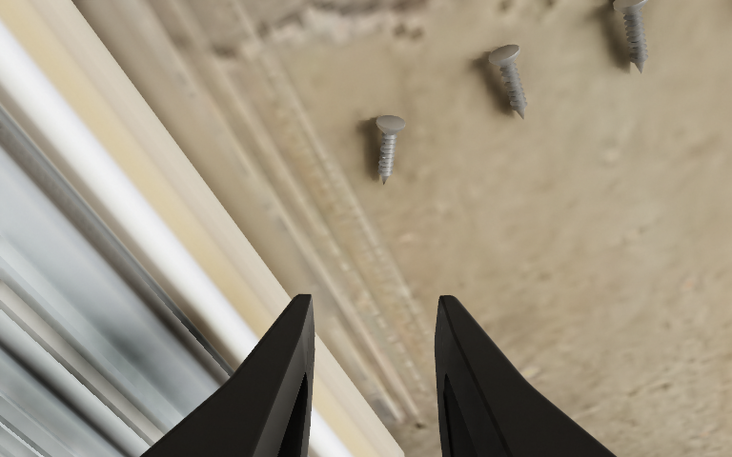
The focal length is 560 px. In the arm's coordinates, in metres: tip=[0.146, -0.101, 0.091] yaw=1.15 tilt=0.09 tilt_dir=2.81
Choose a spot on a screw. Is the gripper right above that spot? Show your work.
Screw: pixel (385, 168)
Going straight down, the gripper lands at: (375, 190)
Gap right in the image ≈ 0.003 m
Gap up in the image ≈ 0.009 m
Image right, in the arm's axes = (cos(yaw), sin(yaw)) = (cos(1.15), sin(1.15)) = (0.408, 0.913)
Image up, in the arm's axes = (-sin(yaw), cos(yaw)) = (-0.913, 0.408)
Move = gap right * image right + gap up * image up = 0.003 * (0.408, 0.913) + 0.009 * (-0.913, 0.408) = (-0.007, 0.006) m
Goal = tip + move = (0.146, -0.101) + (-0.007, 0.006) = (0.139, -0.095) m
Distance to move = sqrt((-0.007)^2 + 0.006^2) = 0.009 m
Lined up (within 0.02 m)? 0.009 < 0.02, so yes
